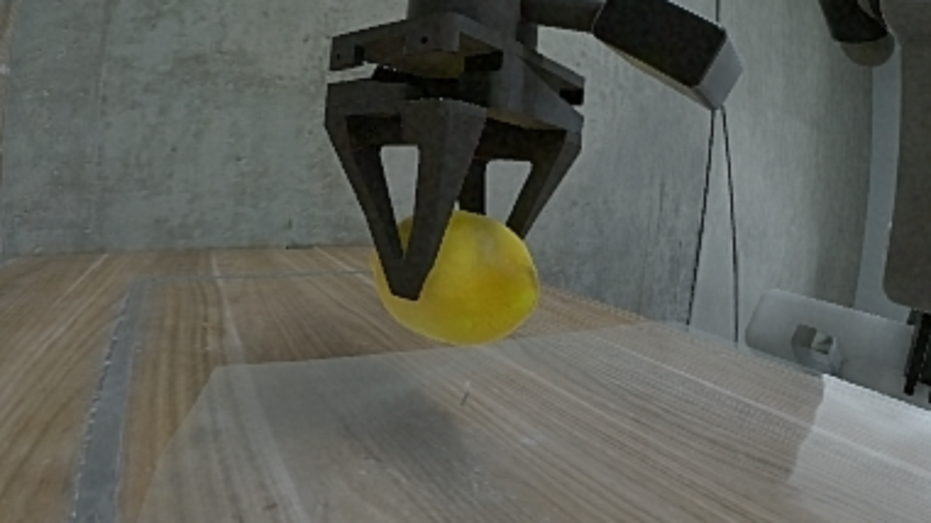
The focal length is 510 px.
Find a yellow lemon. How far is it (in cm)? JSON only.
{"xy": [475, 252], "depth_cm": 18.9}
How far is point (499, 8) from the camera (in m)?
0.172
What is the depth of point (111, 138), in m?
0.596
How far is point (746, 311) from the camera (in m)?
1.601
